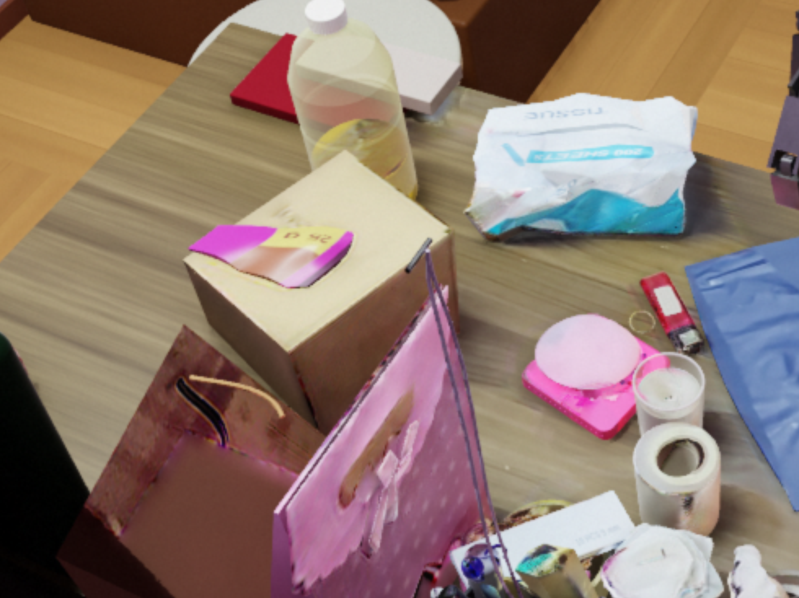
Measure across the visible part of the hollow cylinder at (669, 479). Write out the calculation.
Physical size: about 5.8 cm
Opposite edges: (636, 479), (720, 479)
Size in the image = 720 - 636 = 84 px
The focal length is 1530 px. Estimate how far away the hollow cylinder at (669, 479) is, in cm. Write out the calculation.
Depth = focal length * physical size / size in the image = 1530 * 5.8 / 84 = 105.6 cm
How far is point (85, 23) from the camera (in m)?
2.738
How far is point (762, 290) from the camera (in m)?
1.227
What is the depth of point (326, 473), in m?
0.893
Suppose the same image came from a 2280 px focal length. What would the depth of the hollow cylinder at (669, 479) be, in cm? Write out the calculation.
Depth = focal length * physical size / size in the image = 2280 * 5.8 / 84 = 157.4 cm
